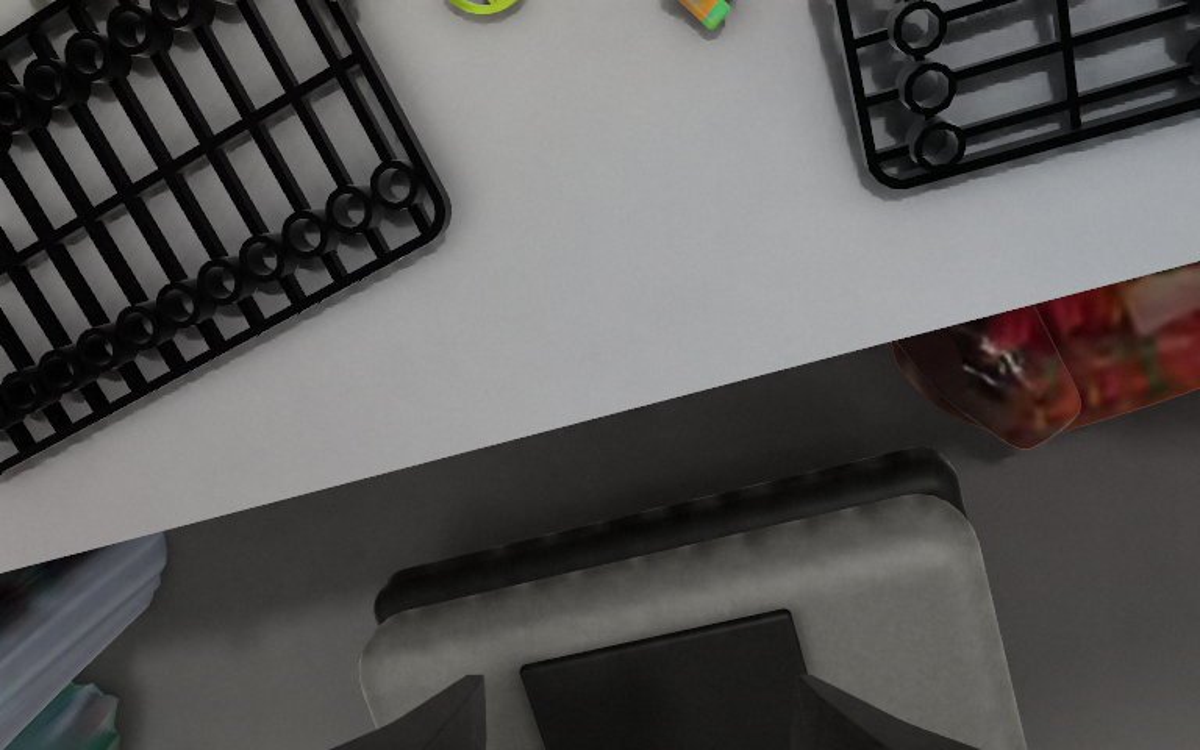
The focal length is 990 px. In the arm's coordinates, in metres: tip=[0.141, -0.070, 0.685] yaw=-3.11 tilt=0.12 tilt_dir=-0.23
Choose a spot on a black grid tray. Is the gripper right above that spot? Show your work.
Black grid tray: pixel (75, 78)
Going straight down, the gripper lands at: (700, 249)
Gap right in the image: about -0.169 m
Gap up in the image: about 0.105 m
Image right, in the arm's axes = (cos(yaw), sin(yaw)) = (cos(-3.11), sin(-3.11)) = (-1.000, -0.032)
Image up, in the arm's axes = (-sin(yaw), cos(yaw)) = (0.032, -1.000)
Move = gap right * image right + gap up * image up = -0.169 * (-1.000, -0.032) + 0.105 * (0.032, -1.000) = (0.172, -0.100) m
New position = tip + move = (0.141, -0.070) + (0.172, -0.100) = (0.313, -0.170) m
Length of the move = sqrt(0.172^2 + (-0.100)^2) = 0.199 m
Lined up (within 0.02 m)? 0.199 >= 0.02, so no
